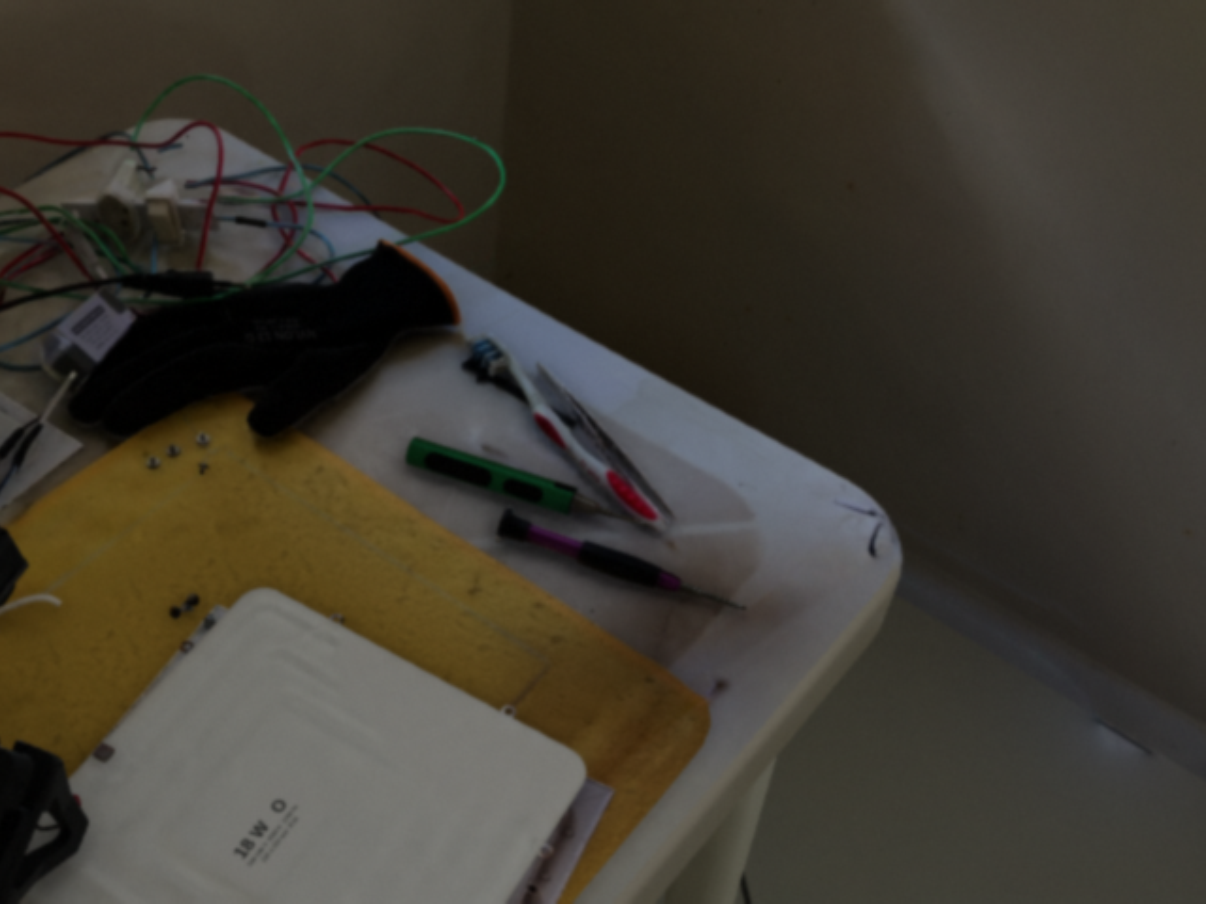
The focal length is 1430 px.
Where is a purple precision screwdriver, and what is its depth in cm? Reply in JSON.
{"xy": [637, 569], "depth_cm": 73.6}
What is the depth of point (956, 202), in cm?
134.3
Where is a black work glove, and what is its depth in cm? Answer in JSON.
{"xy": [245, 326], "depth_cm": 83.7}
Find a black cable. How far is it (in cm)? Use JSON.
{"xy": [200, 285], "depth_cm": 84.5}
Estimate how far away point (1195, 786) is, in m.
1.518
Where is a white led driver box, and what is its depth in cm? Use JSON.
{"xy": [104, 313], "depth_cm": 82.2}
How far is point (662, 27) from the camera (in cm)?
145.3
